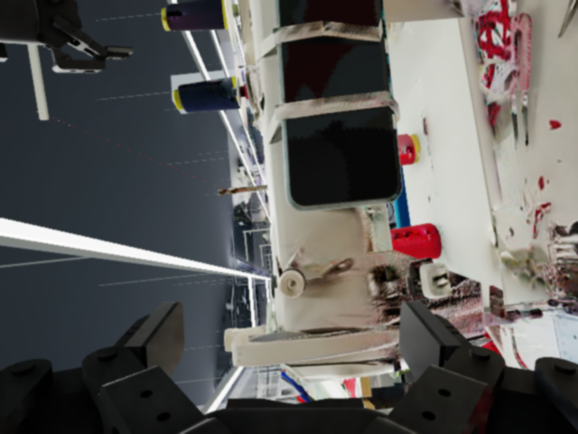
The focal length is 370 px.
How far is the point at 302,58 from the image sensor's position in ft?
0.755

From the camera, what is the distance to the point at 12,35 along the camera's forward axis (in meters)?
0.428

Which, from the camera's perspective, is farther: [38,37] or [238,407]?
[38,37]

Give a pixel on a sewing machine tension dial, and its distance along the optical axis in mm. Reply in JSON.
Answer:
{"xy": [292, 273], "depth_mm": 217}

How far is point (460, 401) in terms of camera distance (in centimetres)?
7.4

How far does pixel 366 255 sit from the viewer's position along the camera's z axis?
0.763ft

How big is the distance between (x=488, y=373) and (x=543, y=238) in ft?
0.847

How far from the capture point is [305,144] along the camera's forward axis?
22.2 cm

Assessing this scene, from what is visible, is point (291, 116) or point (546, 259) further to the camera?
point (546, 259)

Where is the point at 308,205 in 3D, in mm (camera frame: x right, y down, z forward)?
(11, -7, 217)

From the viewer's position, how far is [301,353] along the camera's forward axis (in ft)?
0.661

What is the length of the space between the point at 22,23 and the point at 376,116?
437 millimetres

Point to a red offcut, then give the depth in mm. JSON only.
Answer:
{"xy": [542, 211], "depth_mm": 292}

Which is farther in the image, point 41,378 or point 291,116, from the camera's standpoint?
point 291,116

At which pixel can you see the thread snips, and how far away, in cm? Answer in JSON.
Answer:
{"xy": [519, 38], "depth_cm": 28.5}

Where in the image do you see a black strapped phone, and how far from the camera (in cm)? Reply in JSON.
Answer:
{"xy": [335, 159], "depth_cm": 22.4}

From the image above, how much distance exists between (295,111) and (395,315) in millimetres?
140

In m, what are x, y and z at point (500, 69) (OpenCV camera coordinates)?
(0.186, -0.130, 0.325)

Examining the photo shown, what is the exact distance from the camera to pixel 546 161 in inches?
11.18

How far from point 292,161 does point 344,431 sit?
164 millimetres

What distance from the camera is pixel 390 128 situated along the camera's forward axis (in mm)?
233
